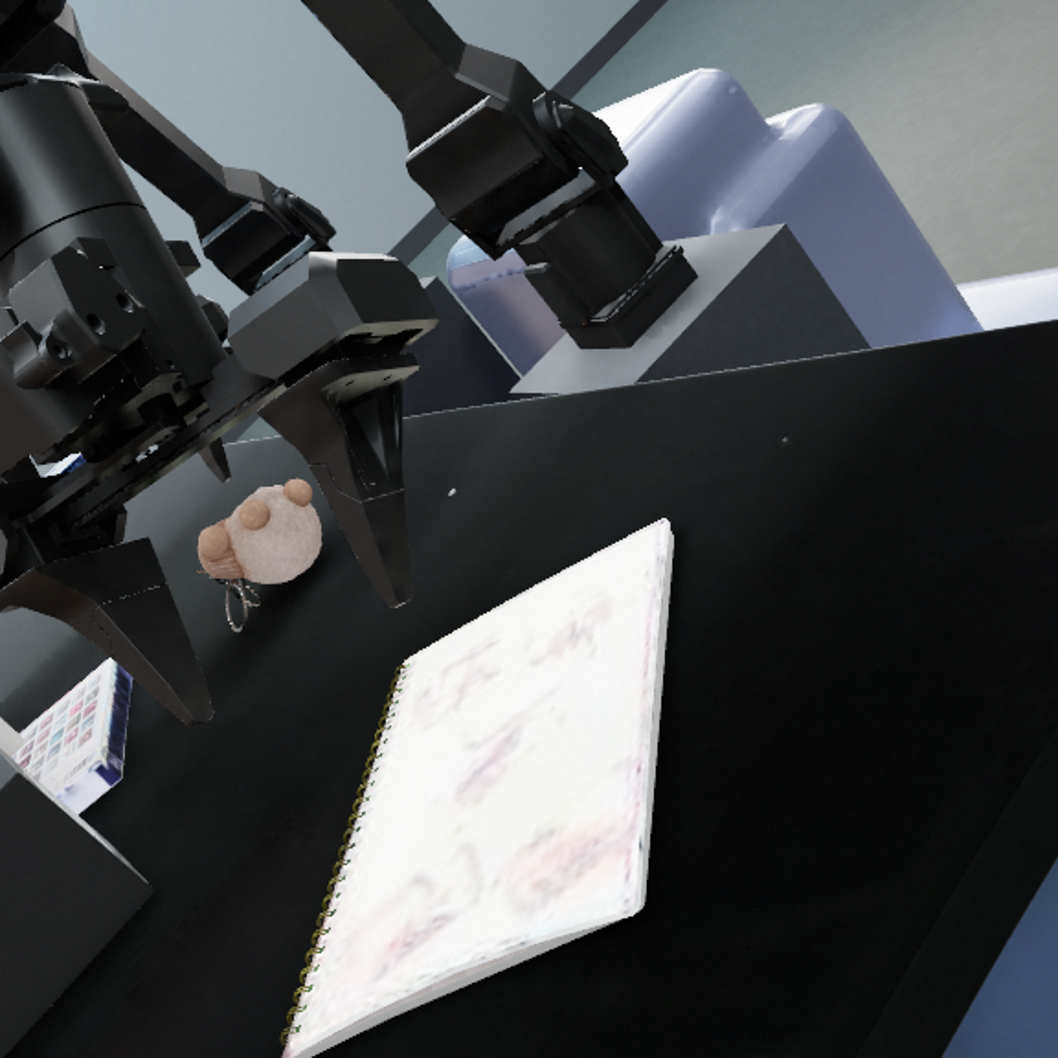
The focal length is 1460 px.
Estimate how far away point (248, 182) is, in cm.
119.6
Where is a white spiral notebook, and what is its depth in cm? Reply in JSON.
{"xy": [542, 818], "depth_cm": 50.0}
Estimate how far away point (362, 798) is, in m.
0.594
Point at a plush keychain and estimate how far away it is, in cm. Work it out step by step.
Position in the image: (280, 553)
Opposite edges: (231, 515), (291, 578)
Apparent size = sqrt((291 - 231)^2 + (578 - 515)^2) = 87 px
True size: about 5.2 cm
Distance = focal length * true size / apparent size = 1460 * 5.2 / 87 = 87.3 cm
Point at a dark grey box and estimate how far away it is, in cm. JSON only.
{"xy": [59, 893], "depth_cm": 65.5}
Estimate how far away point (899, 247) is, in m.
1.119
